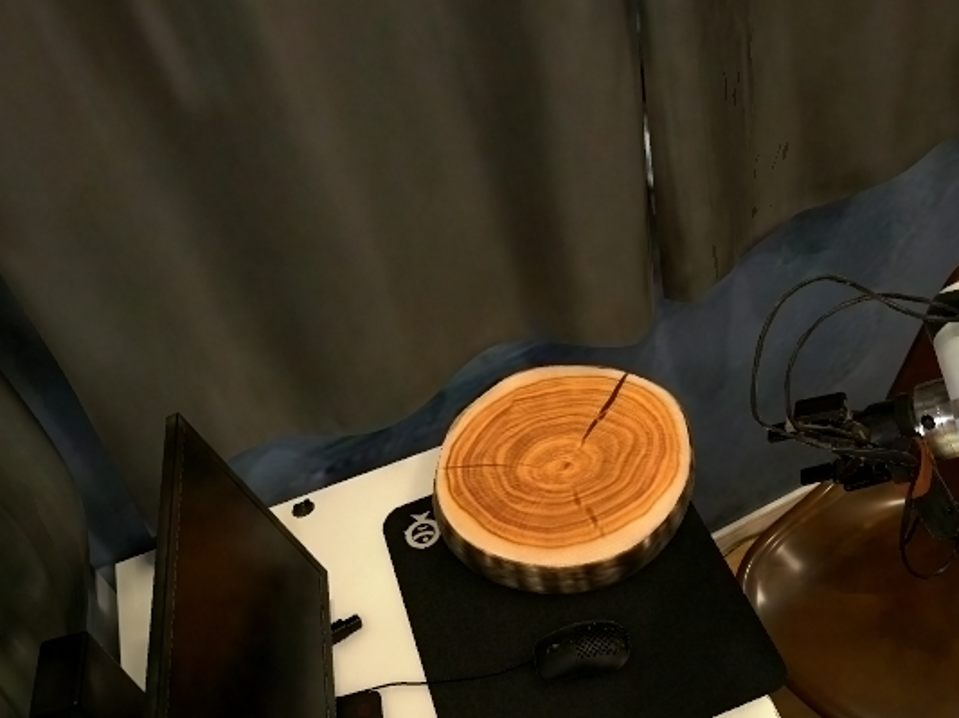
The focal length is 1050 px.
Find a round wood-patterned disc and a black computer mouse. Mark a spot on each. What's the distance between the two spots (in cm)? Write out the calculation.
Round wood-patterned disc: pixel (564, 481), depth ≈ 138.7 cm
Black computer mouse: pixel (603, 641), depth ≈ 126.6 cm
Gap across the image ≈ 18.4 cm
Depth gap = 138.7 - 126.6 = 12.1 cm
Distance = √(gap across the image² + depth gap²) = √(18.4² + 12.1²) = 22.0 cm
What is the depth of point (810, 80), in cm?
139.5
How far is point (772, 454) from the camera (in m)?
2.10
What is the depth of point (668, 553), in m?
1.36
